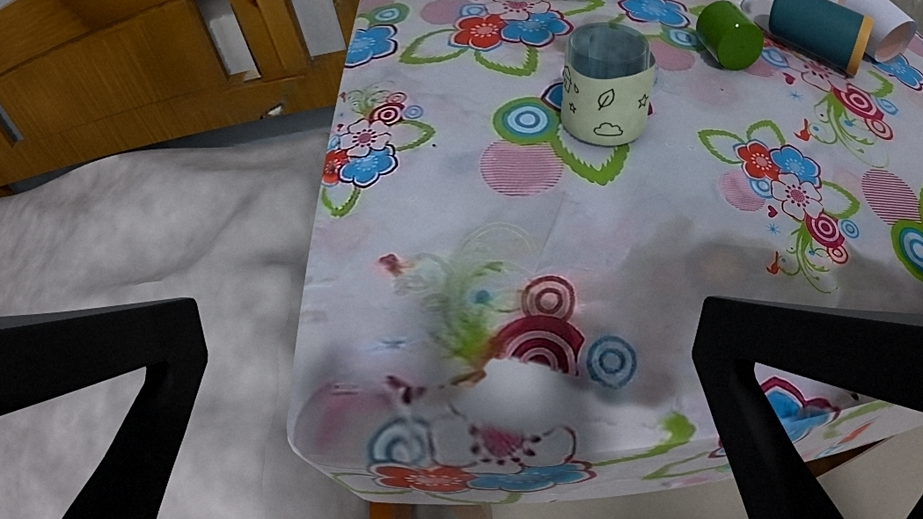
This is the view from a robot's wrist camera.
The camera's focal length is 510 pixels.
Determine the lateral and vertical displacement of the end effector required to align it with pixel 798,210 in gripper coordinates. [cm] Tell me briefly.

It's 24.6cm right and 3.5cm down in the gripper's frame.

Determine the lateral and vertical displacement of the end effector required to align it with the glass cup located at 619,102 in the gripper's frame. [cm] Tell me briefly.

Just 12.0cm right and 2.4cm up.

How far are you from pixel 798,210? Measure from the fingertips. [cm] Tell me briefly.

31.7cm, roughly.

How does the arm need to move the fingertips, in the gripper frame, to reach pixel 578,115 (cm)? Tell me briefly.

9.7cm right, 1.2cm up and 27.1cm forward to get there.

